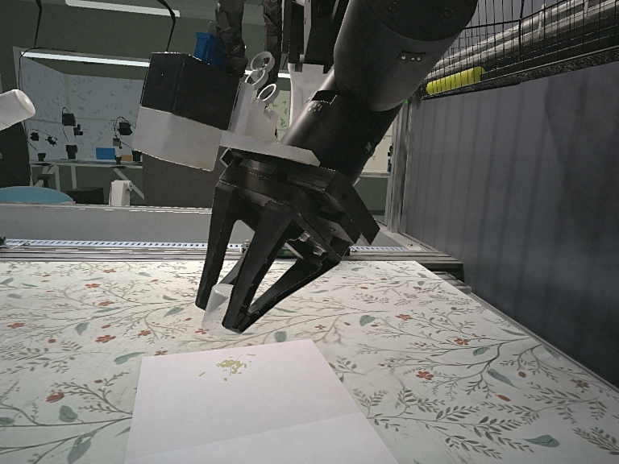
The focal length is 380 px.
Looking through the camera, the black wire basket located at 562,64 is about 31.8 cm away.
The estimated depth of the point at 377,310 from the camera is 48.3 cm.
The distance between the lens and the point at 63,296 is 48.2 cm.
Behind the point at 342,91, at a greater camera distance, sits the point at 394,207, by 74.6 cm.
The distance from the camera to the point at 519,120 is 58.2 cm.
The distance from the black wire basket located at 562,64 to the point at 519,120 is 28.7 cm.
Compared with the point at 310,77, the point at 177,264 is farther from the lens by 10.3 cm.
